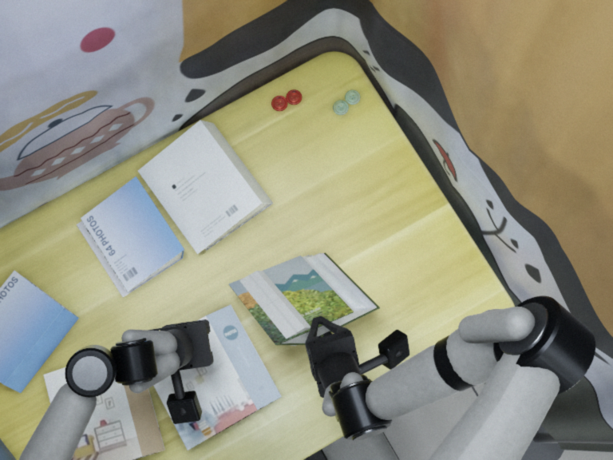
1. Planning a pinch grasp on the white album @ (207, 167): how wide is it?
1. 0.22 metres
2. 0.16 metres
2.
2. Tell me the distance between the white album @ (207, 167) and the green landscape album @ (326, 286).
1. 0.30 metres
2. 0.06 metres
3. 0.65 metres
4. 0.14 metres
1.
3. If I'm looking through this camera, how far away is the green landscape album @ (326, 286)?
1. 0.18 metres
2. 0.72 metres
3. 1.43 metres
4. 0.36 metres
3.
